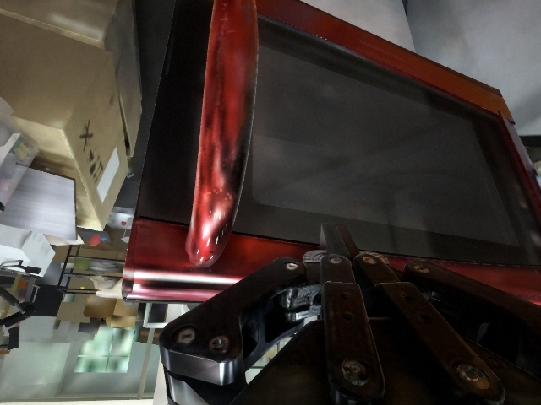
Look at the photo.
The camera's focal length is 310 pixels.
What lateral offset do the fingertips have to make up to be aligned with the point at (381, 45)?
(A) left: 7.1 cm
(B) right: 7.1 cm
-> (B)
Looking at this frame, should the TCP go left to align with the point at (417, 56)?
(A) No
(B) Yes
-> (A)
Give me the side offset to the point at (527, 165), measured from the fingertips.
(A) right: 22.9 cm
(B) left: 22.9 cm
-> (A)
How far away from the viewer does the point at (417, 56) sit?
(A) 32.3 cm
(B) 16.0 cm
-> (A)
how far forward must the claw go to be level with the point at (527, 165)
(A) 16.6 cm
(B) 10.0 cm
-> (A)
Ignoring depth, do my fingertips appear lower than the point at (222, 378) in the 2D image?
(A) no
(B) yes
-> (A)
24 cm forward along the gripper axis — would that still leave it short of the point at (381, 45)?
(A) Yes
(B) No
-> (B)
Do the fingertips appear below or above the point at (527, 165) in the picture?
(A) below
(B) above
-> (A)
